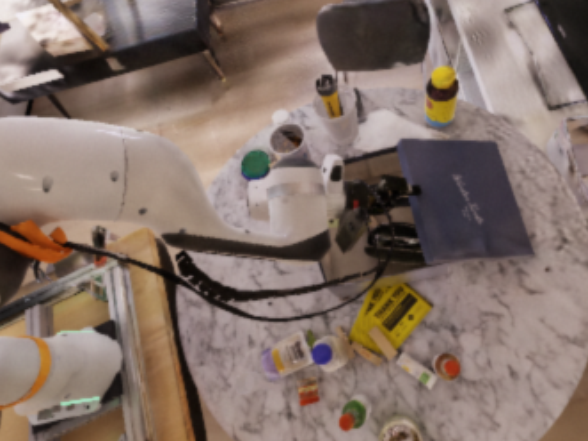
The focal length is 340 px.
between the yellow thank-you card @ (404, 299) and the grey chair @ (379, 41) which is further from camera
Tell me briefly.
Answer: My answer is the grey chair.
How far is the grey chair @ (379, 41) located from the yellow thank-you card @ (404, 299)? Tell me briefly.
Answer: About 983 mm.
depth from camera for pixel (414, 281)
Tell me briefly.
Answer: About 772 mm from the camera.
I want to know how far pixel (489, 223) is from pixel (500, 242). Tell me briefly.
Answer: About 50 mm, straight-line.
Say which is nearer to the lens: pixel (500, 242) or pixel (127, 153). Tell me briefly.
Answer: Pixel (127, 153) is nearer.
